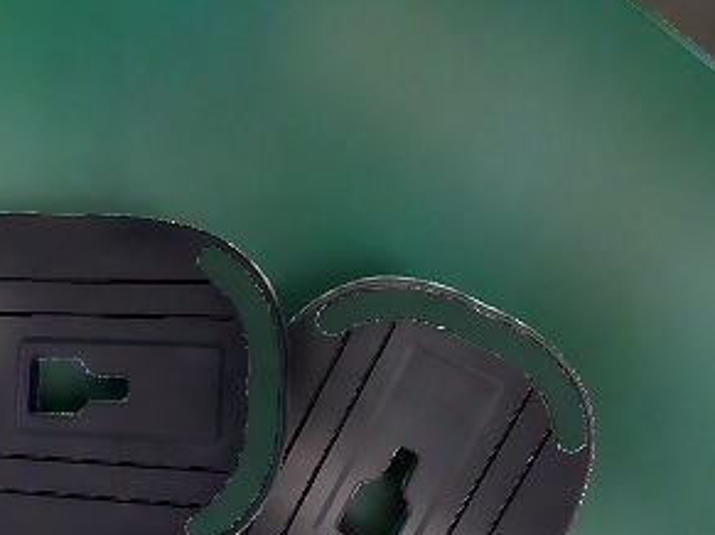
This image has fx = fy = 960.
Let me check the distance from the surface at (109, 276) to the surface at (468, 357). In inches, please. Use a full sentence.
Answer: The distance from the surface at (109, 276) to the surface at (468, 357) is 3.4 inches.
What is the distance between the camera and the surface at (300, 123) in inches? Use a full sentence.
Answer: The camera sees the surface at (300, 123) at a depth of 10.6 inches.
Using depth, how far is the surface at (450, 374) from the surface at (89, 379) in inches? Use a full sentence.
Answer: A straight line from the surface at (450, 374) to the surface at (89, 379) would be 3.9 inches long.
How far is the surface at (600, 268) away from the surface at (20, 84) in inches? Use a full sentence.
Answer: From the surface at (600, 268) to the surface at (20, 84) it is 6.7 inches.
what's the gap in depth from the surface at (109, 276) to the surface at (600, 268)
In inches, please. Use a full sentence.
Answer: The depth of the surface at (600, 268) minus the depth of the surface at (109, 276) comes out to 2.0 inches.
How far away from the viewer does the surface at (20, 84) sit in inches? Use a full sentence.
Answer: Measured from the camera, the surface at (20, 84) is 10.3 inches away.
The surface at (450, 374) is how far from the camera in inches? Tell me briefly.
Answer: The scene depth at the surface at (450, 374) is 8.9 inches.
